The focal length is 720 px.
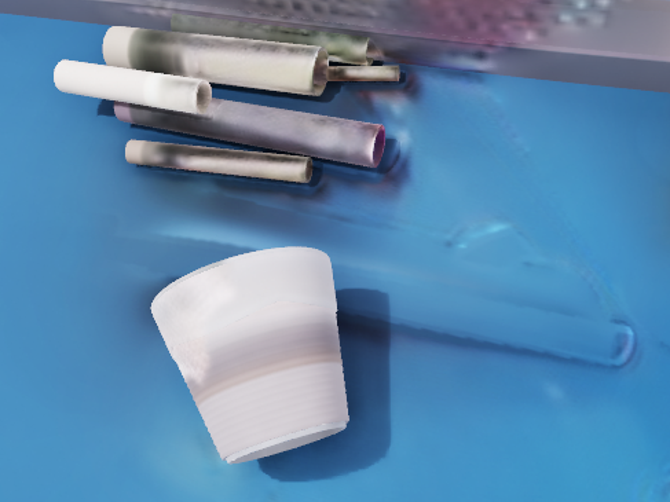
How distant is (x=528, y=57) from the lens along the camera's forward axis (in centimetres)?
36.5

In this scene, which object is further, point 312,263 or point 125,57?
point 125,57

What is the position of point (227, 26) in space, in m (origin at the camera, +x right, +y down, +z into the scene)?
(-0.062, -0.129, 0.412)

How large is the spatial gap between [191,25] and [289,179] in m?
0.124

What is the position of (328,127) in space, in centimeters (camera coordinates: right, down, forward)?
(-0.4, -6.2, 36.1)

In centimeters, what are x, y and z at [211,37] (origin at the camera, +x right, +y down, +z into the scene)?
(-6.9, -11.9, 40.0)

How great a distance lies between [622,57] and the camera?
34.9 centimetres

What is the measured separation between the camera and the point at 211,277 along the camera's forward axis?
0.269 meters

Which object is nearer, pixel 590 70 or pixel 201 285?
pixel 201 285

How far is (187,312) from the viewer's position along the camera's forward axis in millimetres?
272

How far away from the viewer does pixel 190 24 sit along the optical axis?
42.0 cm

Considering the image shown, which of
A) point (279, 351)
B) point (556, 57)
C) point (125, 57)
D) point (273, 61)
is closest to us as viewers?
point (279, 351)

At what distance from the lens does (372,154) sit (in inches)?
13.99

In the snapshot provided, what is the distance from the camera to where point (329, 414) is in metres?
0.272

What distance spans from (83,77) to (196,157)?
7.8cm

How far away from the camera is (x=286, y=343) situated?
26.9cm

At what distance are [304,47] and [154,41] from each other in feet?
0.293

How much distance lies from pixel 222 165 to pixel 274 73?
5.8 cm

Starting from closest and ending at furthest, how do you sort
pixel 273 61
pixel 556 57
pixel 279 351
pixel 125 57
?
pixel 279 351 < pixel 556 57 < pixel 273 61 < pixel 125 57

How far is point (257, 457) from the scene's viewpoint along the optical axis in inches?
11.93

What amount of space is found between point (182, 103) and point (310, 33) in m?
0.083

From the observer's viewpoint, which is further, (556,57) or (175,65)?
(175,65)

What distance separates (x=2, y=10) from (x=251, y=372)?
35.5 centimetres
